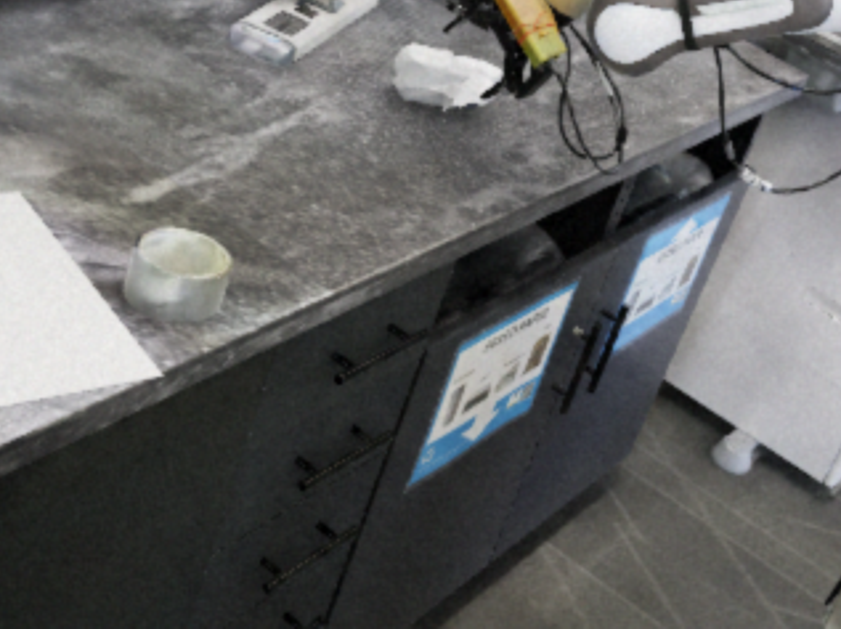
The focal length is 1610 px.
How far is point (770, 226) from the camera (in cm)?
297.1
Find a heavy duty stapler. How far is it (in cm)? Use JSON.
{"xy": [327, 3], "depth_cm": 209.2}
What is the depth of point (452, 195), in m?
1.791
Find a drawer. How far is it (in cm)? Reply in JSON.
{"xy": [234, 585], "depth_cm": 172.6}
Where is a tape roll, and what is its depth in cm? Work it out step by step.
Location: (163, 287)
Edge pixels: (129, 264), (225, 287)
Size in pixels = √((225 - 129)² + (287 - 264)²) = 99 px
Physical size ≈ 8.5 cm
Distance = focal length · physical size / size in pixels = 1610 · 8.5 / 99 = 138.2 cm
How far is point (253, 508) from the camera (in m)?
1.668
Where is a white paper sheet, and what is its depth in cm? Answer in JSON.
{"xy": [3, 341], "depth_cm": 131.6}
